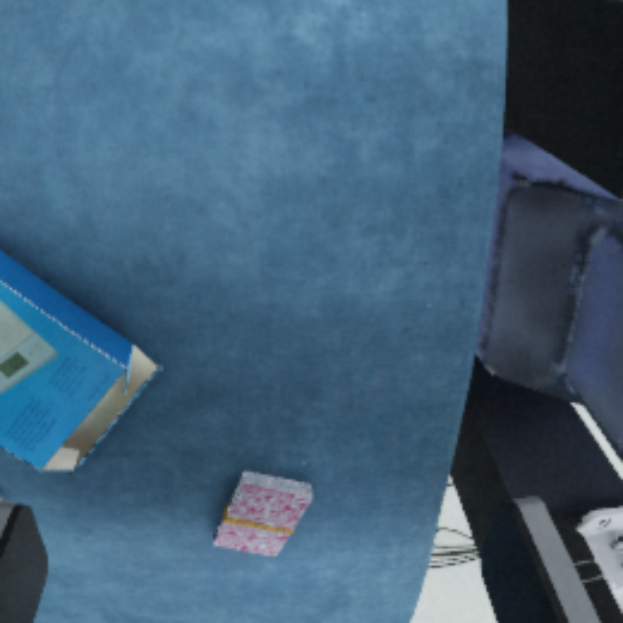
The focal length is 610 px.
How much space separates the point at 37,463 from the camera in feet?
1.412

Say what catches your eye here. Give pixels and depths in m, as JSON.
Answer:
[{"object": "blue kitchen scale box", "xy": [25, 331], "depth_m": 0.369}]

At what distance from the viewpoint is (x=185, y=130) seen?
0.342 m

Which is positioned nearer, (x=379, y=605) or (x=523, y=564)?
(x=523, y=564)

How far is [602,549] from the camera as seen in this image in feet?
1.823

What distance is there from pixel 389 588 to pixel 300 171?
0.455 m

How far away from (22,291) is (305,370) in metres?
0.202

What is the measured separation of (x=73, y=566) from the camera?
549mm

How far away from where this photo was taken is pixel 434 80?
340 millimetres

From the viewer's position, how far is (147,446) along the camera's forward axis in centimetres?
46.6

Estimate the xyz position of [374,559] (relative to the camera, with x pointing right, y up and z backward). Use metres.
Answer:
(0.065, -0.246, -0.566)

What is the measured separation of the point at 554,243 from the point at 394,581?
0.384 m

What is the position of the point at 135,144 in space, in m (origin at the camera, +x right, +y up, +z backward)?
(-0.106, 0.098, -0.343)

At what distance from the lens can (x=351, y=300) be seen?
0.412 metres

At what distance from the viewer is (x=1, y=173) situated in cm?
34.4

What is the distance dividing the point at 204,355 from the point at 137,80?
0.640 ft

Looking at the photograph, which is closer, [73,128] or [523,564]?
[523,564]

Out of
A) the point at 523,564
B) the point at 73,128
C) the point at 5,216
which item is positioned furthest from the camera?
the point at 5,216
